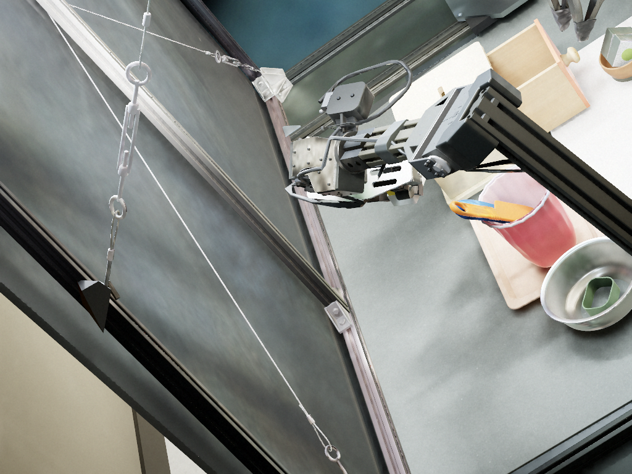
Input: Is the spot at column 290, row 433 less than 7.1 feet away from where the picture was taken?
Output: yes
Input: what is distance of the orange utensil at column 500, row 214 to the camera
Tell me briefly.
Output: Around 6.3 feet.
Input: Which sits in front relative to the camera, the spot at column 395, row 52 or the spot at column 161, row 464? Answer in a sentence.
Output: The spot at column 395, row 52 is nearer.
